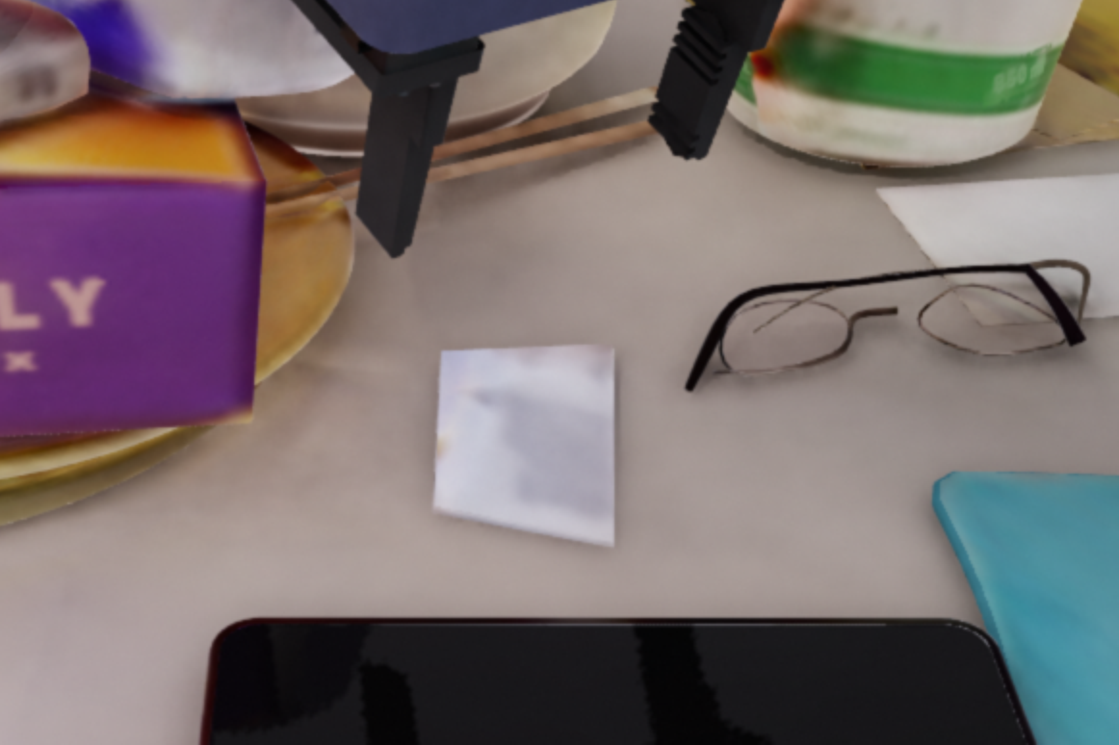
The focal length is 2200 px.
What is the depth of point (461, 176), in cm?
68.4
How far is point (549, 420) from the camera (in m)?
0.57
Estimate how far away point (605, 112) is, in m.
0.74
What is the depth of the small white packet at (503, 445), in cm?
55.3
